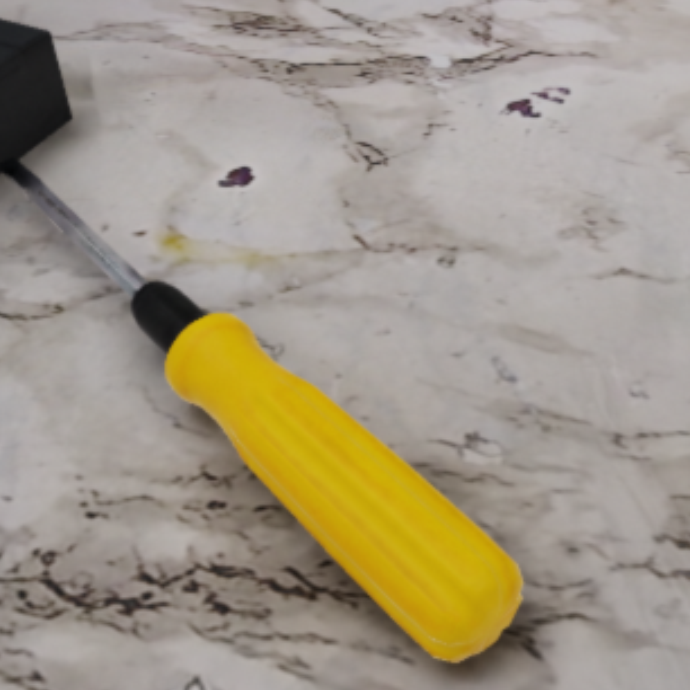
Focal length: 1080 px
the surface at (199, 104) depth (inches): 11.7
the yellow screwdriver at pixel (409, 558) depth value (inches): 6.4
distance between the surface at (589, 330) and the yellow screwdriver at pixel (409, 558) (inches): 3.2
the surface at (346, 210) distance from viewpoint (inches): 10.1
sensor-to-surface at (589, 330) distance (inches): 8.8
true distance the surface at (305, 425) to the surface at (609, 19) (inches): 7.9
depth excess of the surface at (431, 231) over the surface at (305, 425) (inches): 2.7
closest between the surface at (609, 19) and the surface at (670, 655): surface at (670, 655)
